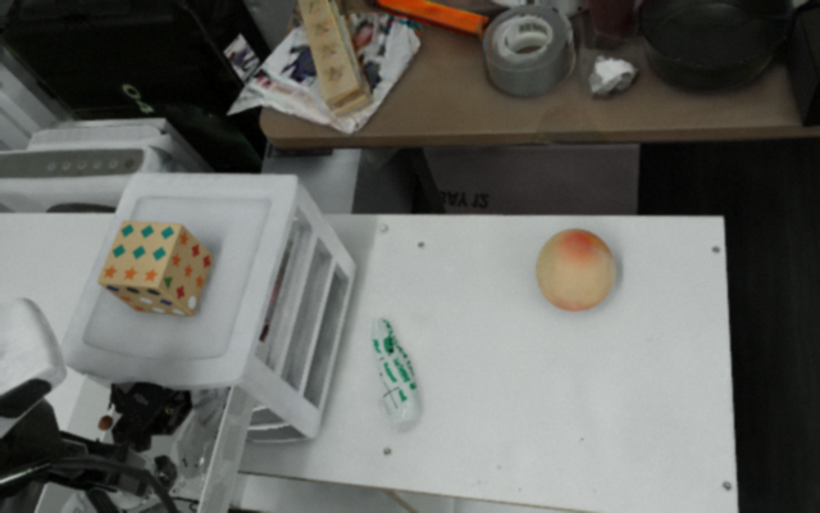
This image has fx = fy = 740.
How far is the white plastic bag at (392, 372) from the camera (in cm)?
75.3
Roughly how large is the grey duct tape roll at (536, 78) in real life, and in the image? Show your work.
Actual size: about 12.3 cm
Edges: (524, 5), (533, 94)
Size in pixels = sqrt((533 - 524)^2 + (94 - 5)^2) = 89 px
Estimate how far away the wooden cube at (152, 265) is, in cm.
58.5
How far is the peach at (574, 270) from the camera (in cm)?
70.4
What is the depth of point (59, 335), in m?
0.860
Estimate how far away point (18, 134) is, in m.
1.754
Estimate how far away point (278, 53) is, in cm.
110.3
